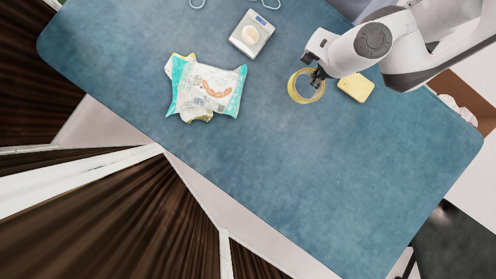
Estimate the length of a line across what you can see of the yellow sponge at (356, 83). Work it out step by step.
Actual size ≈ 7.9 cm
Edge pixels: (349, 94), (362, 75)
Size in the image = sqrt((362 - 349)^2 + (94 - 75)^2) = 23 px
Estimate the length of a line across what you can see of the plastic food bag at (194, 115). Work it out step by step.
Actual size ≈ 10.3 cm
Edge pixels: (180, 117), (213, 114)
Size in the image = sqrt((213 - 180)^2 + (117 - 114)^2) = 33 px
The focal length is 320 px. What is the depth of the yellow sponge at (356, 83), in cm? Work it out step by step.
Distance from the camera = focal length * actual size / size in the image = 320 * 7.9 / 23 = 109.9 cm
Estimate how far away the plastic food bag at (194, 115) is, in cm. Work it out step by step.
Distance from the camera = focal length * actual size / size in the image = 320 * 10.3 / 33 = 99.9 cm
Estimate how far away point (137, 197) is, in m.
0.911
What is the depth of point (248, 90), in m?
1.053
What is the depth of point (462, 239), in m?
1.478
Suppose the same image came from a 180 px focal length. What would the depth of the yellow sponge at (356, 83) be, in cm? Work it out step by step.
Distance from the camera = focal length * actual size / size in the image = 180 * 7.9 / 23 = 61.8 cm
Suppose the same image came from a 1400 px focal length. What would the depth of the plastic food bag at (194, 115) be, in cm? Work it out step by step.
Distance from the camera = focal length * actual size / size in the image = 1400 * 10.3 / 33 = 437.0 cm
